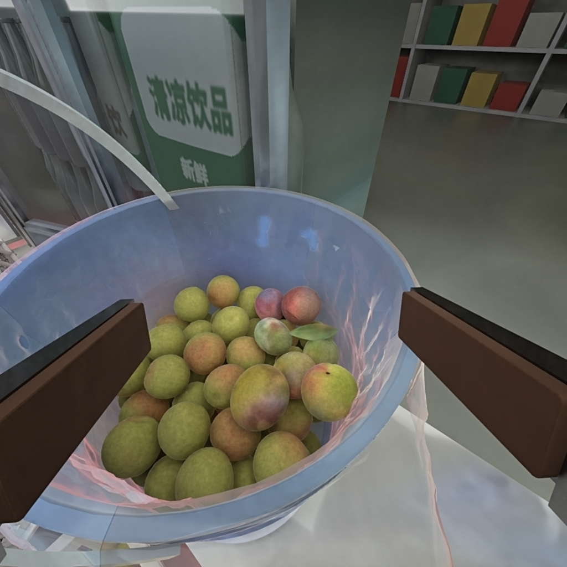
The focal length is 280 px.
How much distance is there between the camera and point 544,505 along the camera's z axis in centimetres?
39.9

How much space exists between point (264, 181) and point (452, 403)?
0.510 m

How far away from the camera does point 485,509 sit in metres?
0.395

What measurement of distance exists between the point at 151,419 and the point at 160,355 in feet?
0.224

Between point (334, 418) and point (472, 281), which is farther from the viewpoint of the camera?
point (472, 281)

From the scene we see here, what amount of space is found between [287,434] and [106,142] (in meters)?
0.315

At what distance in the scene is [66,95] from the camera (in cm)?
42.5

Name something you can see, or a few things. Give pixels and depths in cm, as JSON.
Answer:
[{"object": "yellow-green peach", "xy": [261, 384], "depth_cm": 23.7}, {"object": "leaf", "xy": [328, 331], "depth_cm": 31.0}, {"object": "green peach", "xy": [337, 388], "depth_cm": 23.1}]

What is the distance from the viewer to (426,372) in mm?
554

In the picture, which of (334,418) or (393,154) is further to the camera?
(393,154)

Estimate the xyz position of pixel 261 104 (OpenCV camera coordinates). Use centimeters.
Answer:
(-2.3, -18.4, 28.4)

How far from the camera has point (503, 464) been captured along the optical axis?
0.437 metres

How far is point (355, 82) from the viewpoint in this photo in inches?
17.54

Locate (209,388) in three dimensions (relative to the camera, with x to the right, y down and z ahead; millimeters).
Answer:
(-75, 105, 277)

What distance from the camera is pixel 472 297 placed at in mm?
714

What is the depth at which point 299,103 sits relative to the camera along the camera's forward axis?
36.4 cm

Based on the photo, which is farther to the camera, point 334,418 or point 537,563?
point 537,563
